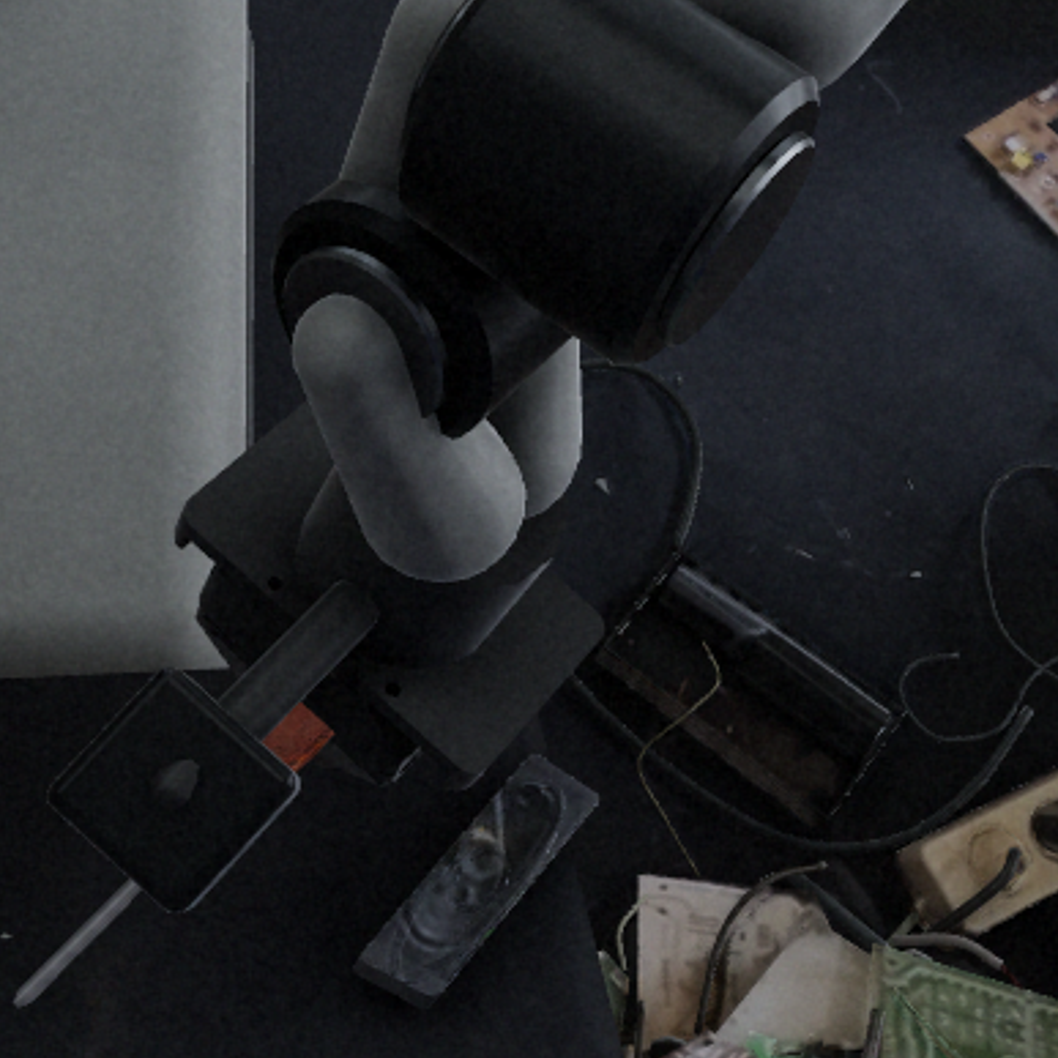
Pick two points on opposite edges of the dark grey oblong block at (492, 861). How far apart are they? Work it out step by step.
Real size ≈ 9.0 cm
Edge pixels: (388, 989), (565, 773)
Size in the image = √((565 - 388)² + (989 - 773)²) = 279 px
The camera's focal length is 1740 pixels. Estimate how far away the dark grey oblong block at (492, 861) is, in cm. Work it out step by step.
Depth = focal length × real size / size in the image = 1740 × 9.0 / 279 = 56.1 cm
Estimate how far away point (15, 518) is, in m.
0.808
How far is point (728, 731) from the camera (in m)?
1.053
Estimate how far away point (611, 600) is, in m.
1.079
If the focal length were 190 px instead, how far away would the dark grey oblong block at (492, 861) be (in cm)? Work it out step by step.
Depth = focal length × real size / size in the image = 190 × 9.0 / 279 = 6.1 cm
